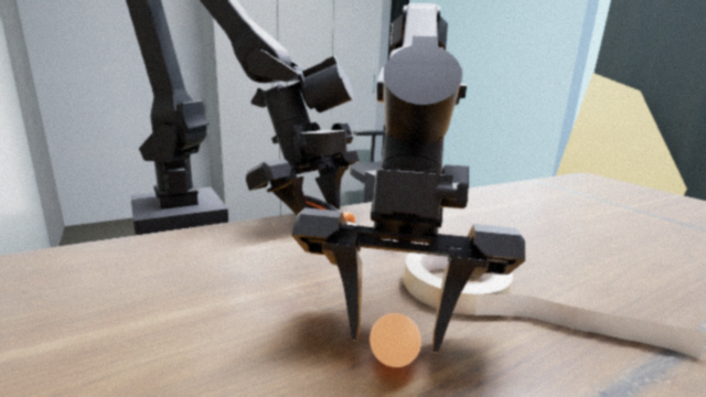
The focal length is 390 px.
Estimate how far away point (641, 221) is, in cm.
67.7
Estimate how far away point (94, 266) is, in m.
0.450
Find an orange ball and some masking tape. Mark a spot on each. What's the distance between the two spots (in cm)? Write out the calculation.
Orange ball: at (388, 335), depth ≈ 29.7 cm
Masking tape: at (487, 299), depth ≈ 38.2 cm
Difference in the image plane ≈ 10.4 cm
Depth difference = 38.2 - 29.7 = 8.5 cm
Distance = √(difference in the image plane² + depth difference²) = √(10.4² + 8.5²) = 13.4 cm
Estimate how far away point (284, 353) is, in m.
0.324
